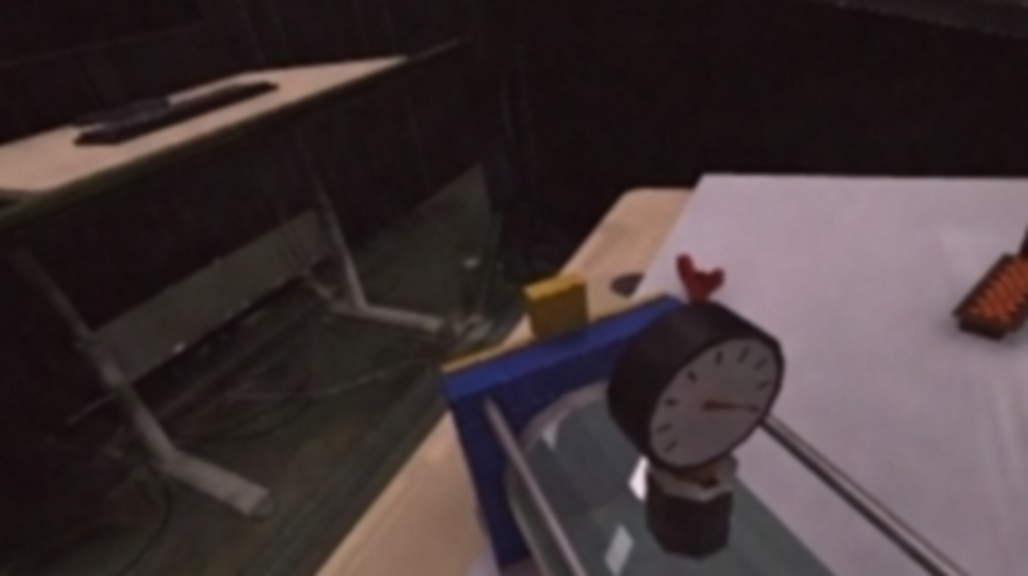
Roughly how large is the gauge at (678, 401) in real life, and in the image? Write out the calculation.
True size: about 4.2 cm
Endpoints: (638, 451), (747, 319)
Size in pixels = sqrt((747 - 638)^2 + (451 - 319)^2) = 171 px
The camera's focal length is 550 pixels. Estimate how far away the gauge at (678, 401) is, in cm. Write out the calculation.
Depth = focal length * true size / size in pixels = 550 * 4.2 / 171 = 13.5 cm
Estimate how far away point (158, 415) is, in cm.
158.9
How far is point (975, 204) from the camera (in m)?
0.541
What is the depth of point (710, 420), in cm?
14.0
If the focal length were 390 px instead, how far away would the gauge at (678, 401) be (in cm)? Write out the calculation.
Depth = focal length * true size / size in pixels = 390 * 4.2 / 171 = 9.6 cm
